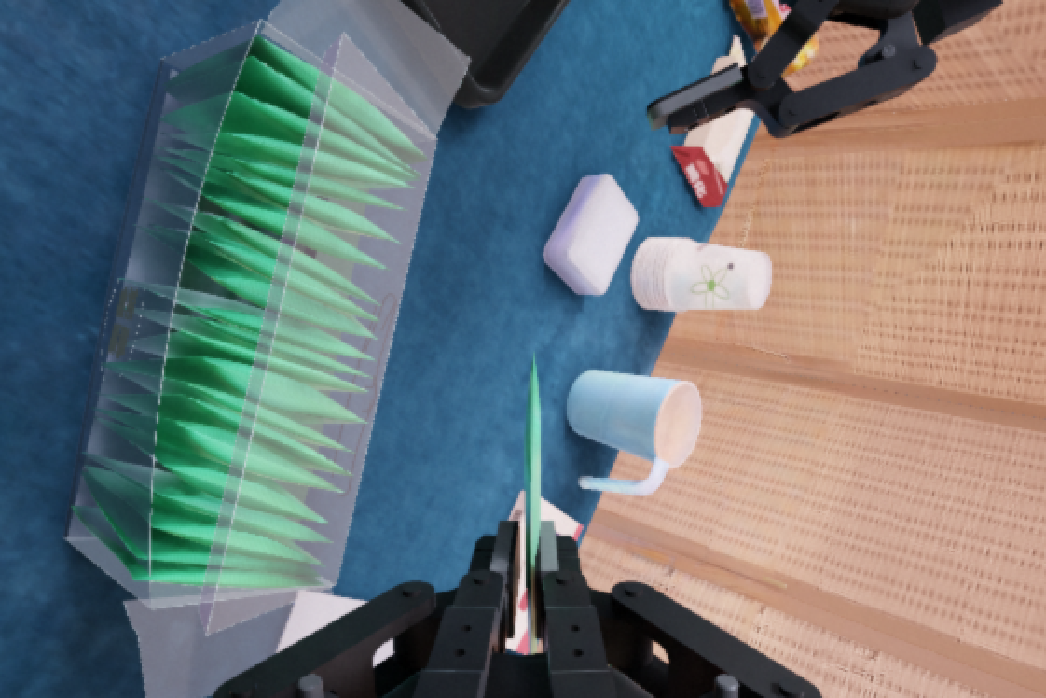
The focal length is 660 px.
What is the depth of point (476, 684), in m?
0.128
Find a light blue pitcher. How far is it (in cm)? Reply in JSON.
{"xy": [670, 433], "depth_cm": 61.9}
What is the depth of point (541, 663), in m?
0.147
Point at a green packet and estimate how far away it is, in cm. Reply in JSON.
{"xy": [534, 430], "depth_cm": 21.1}
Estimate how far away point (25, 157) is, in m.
0.291
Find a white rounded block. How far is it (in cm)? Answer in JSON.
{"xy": [597, 221], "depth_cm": 55.2}
